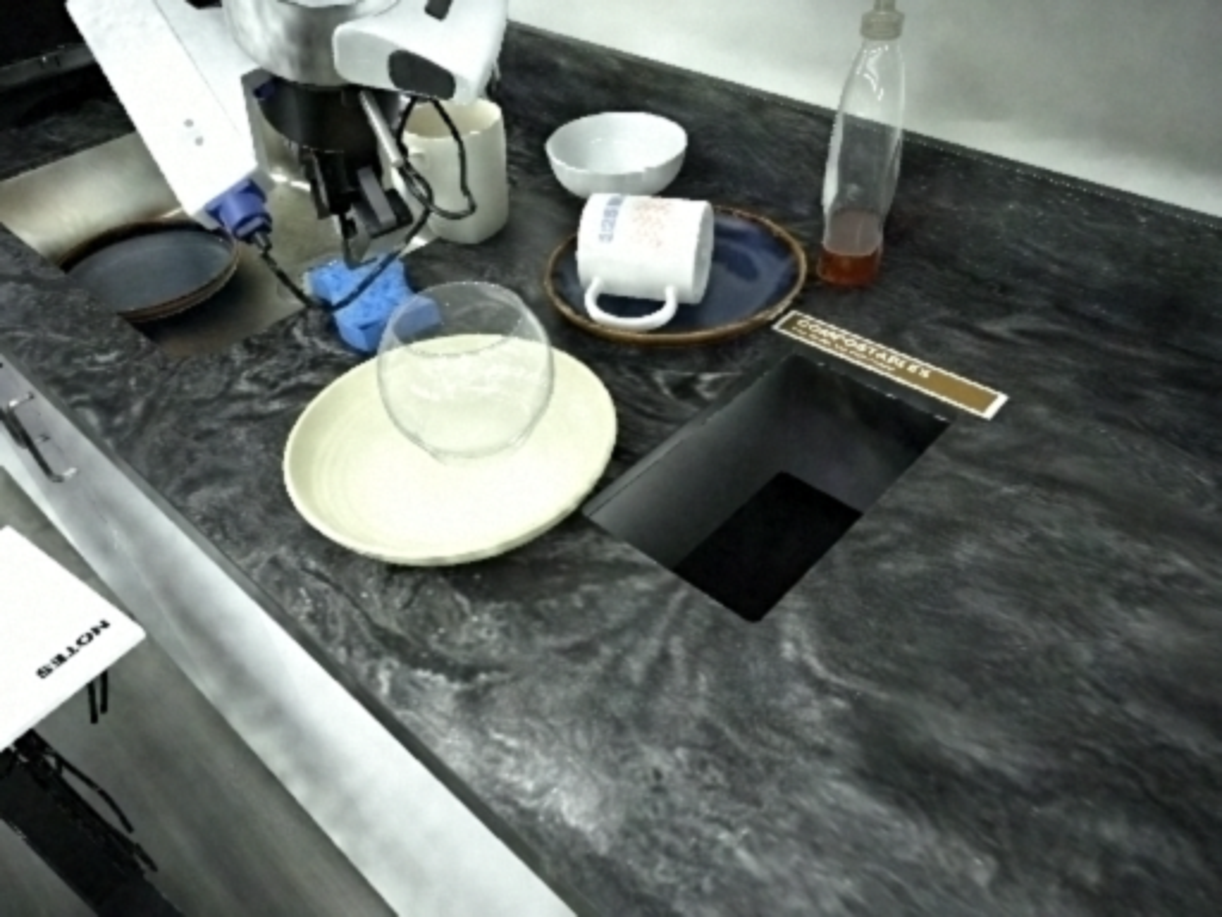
What does the glass bowl at (459, 371) measure across? Round it.
around 11 centimetres
What's the biggest dimension of the clear soap bottle at (872, 192)? Round it.
around 19 centimetres
Hey, how wide's the clear soap bottle at (872, 192)? Round it.
around 6 centimetres
Which of the two, the white bowl at (640, 154) or the pale yellow-green plate at (363, 464), is further from the camera?
the white bowl
Can you tell how far the glass bowl at (459, 371) is from the camera? Round it.
around 58 centimetres
What's the depth of the white printed mug at (674, 242) in this frame? Round it.
around 72 centimetres
